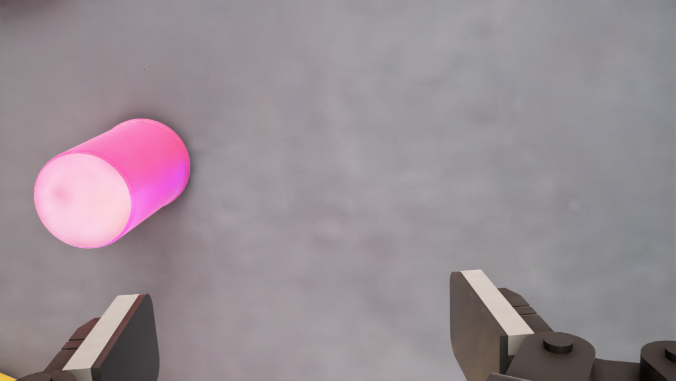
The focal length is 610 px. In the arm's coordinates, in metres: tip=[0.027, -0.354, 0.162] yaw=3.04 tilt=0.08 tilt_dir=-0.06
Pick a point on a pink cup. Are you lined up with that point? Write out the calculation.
Pink cup: pixel (69, 202)
Going straight down, the gripper lands at: (318, 225)
Gap right in the image ≈ -0.065 m
Gap up in the image ≈ 0.026 m
Image right, in the arm's axes = (cos(yaw), sin(yaw)) = (cos(3.04), sin(3.04)) = (-0.995, 0.101)
Image up, in the arm's axes = (-sin(yaw), cos(yaw)) = (-0.101, -0.995)
Move = gap right × image right + gap up × image up = -0.065 × (-0.995, 0.101) + 0.026 × (-0.101, -0.995) = (0.062, -0.032) m
Target = tip + move = (0.027, -0.354) + (0.062, -0.032) = (0.089, -0.386) m
Length of the move = √(0.062² + (-0.032)²) = 0.070 m
Lined up (within 0.02 m)? 0.070 ≥ 0.02, so no
